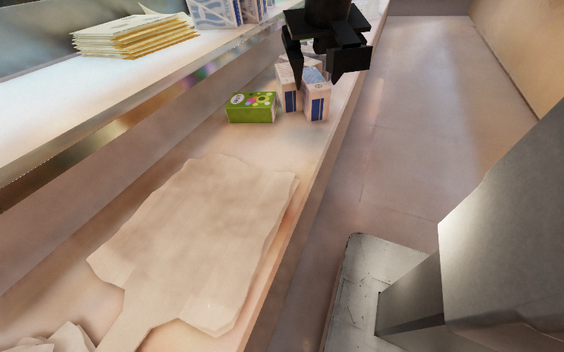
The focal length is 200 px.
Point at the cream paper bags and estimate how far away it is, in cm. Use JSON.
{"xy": [93, 30], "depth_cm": 36.0}
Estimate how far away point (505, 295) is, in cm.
18.6
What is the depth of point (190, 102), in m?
0.38
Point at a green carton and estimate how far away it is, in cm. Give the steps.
Pixel: (258, 106)
Opposite edges: (224, 107), (277, 107)
Size in the image = 277 - 224 = 53 px
Physical size ~ 10.6 cm
Distance from the camera = focal length * physical size / size in the image = 200 * 10.6 / 53 = 40.0 cm
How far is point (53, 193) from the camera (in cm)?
23.3
